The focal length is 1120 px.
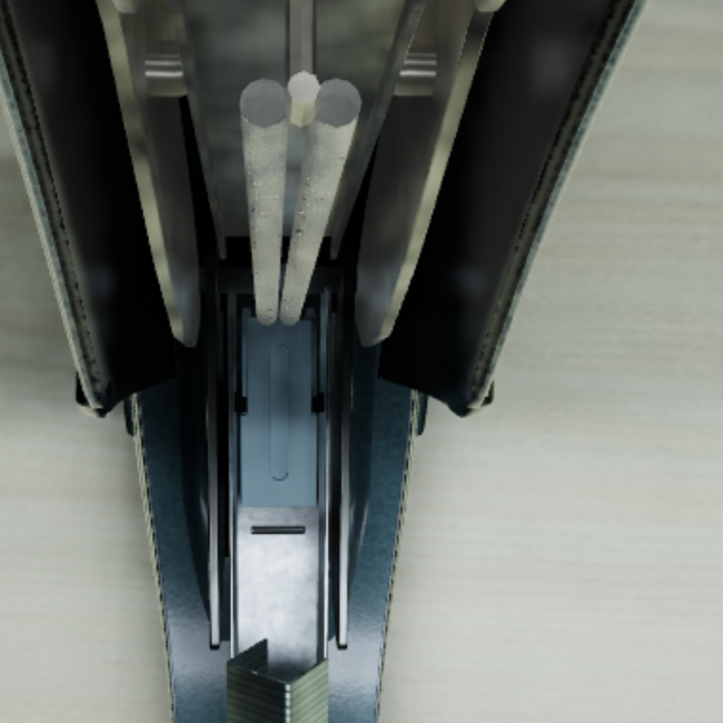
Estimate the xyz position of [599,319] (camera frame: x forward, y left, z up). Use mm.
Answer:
(206, -42, 7)

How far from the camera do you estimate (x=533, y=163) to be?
0.078 m

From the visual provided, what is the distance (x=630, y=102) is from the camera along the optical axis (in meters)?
0.199

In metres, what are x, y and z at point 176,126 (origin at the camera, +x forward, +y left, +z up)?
(0.119, 0.020, 0.025)

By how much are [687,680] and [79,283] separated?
0.566 ft

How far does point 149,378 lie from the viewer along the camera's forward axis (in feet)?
0.522

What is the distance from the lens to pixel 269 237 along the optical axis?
9.8 centimetres

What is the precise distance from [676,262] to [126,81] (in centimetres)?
14.5

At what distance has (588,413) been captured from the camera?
21.0 cm

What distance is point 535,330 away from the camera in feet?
0.675

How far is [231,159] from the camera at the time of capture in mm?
116

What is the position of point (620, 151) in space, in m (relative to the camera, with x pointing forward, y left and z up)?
(0.200, -0.045, 0.036)

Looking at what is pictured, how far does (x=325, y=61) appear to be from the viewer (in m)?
0.088

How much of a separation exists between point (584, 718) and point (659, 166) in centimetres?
10.6

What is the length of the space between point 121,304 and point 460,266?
4.5 centimetres

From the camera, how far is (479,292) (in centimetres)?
10.4
